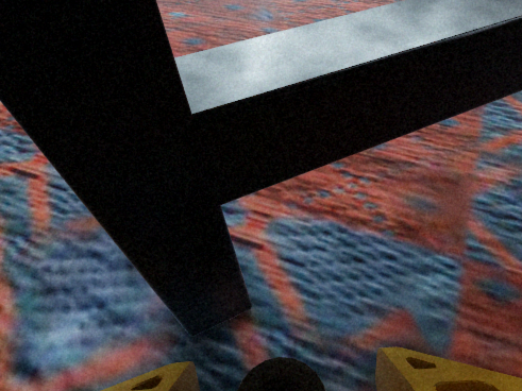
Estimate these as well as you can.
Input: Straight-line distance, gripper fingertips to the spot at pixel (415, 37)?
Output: 8.2 cm
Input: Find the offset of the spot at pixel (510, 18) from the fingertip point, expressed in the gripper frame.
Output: right 5.0 cm, up 8.1 cm, forward 1.5 cm
